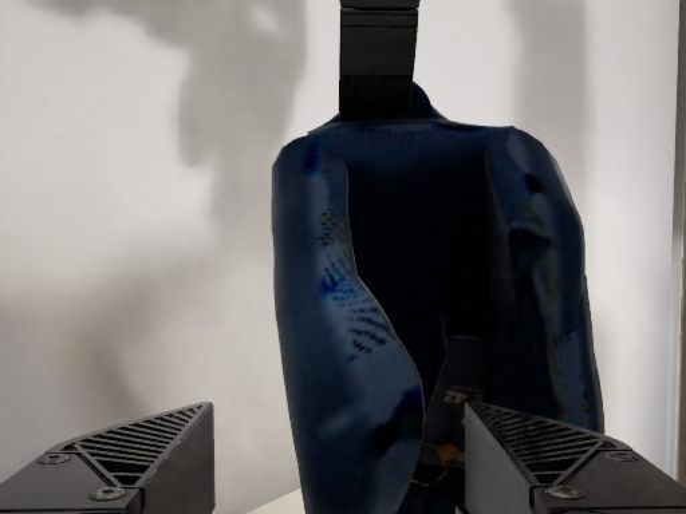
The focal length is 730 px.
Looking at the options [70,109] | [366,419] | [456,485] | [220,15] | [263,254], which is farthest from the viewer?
[263,254]

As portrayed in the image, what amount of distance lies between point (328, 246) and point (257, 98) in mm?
309

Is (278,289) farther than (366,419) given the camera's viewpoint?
Yes

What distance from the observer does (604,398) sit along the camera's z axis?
0.822 m

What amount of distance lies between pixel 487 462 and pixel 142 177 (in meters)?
0.363

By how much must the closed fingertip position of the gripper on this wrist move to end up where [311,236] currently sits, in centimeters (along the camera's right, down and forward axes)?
(-0.9, -5.6, 4.0)

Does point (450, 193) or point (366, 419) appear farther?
point (450, 193)

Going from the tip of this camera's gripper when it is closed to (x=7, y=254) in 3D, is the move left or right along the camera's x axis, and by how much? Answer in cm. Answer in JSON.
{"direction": "left", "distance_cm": 19.5}

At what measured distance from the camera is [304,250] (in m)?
0.223

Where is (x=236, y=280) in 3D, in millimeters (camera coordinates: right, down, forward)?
(-76, 17, 517)

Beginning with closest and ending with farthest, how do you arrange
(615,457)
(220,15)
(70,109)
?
(615,457)
(70,109)
(220,15)

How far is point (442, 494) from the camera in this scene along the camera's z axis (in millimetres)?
366

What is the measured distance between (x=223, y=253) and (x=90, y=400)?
13.0cm

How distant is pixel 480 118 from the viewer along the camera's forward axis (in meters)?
0.636

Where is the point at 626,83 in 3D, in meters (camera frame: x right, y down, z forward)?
(0.295, -0.180, 0.754)

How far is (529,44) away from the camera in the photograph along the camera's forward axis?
25.94 inches

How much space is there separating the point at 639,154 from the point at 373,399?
707mm

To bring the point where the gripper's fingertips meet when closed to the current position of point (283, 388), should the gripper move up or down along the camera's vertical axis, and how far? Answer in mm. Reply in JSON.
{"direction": "down", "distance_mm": 52}

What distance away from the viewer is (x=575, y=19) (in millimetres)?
691

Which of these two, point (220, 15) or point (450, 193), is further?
point (220, 15)

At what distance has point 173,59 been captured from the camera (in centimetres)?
46.5

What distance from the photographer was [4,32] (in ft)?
1.329

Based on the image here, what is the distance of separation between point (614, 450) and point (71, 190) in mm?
379

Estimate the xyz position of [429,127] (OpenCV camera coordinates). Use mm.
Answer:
(32, -48, 268)

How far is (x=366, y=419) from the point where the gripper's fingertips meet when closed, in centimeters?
2.2

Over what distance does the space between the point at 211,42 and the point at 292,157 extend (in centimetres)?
24.7

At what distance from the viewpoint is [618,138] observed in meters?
0.761
